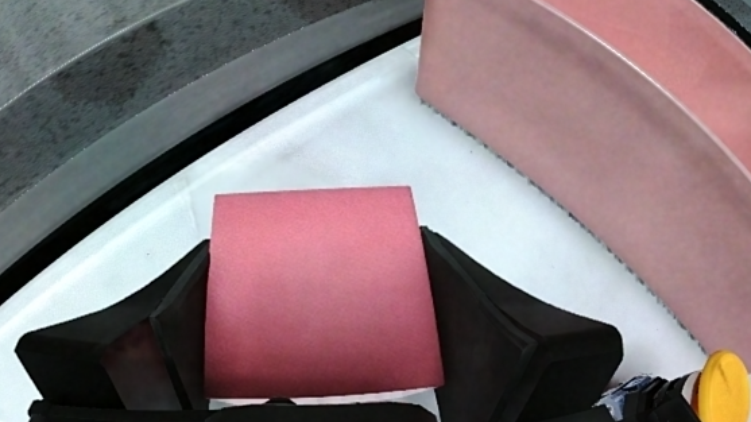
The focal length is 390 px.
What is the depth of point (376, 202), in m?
0.11
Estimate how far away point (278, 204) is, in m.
0.11
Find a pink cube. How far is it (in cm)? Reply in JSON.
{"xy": [304, 260], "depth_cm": 10.4}
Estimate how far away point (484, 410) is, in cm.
6.5
